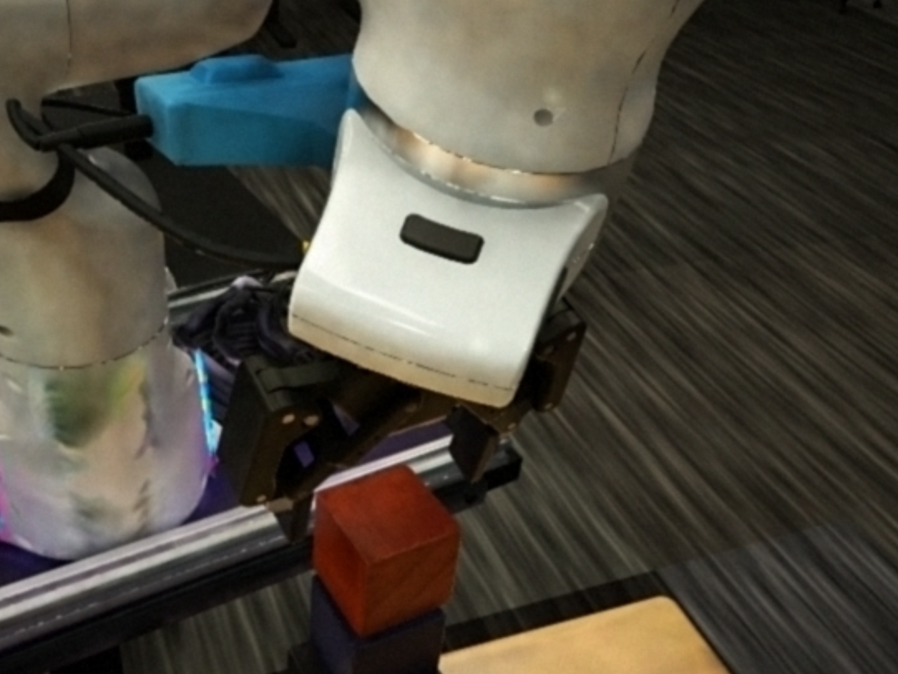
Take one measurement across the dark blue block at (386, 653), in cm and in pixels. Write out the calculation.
Actual size ≈ 6.8 cm
Edges: (310, 641), (439, 662)
Size in pixels = √((439 − 310)² + (662 − 641)²) = 131 px
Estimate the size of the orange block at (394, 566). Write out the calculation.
Actual size ≈ 7.0 cm
Edges: (359, 478), (414, 616)
Size in pixels = √((414 − 359)² + (616 − 478)²) = 149 px
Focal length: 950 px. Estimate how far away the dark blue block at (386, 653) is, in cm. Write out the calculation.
Distance from the camera = focal length × actual size / size in pixels = 950 × 6.8 / 131 = 49.3 cm
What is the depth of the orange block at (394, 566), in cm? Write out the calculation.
Distance from the camera = focal length × actual size / size in pixels = 950 × 7.0 / 149 = 44.6 cm
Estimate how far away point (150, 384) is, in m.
0.563
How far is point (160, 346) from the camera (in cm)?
56.1
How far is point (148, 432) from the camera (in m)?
0.578
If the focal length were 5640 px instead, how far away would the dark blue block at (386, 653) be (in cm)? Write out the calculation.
Distance from the camera = focal length × actual size / size in pixels = 5640 × 6.8 / 131 = 292.8 cm
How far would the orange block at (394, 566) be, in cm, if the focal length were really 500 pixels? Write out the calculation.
Distance from the camera = focal length × actual size / size in pixels = 500 × 7.0 / 149 = 23.5 cm
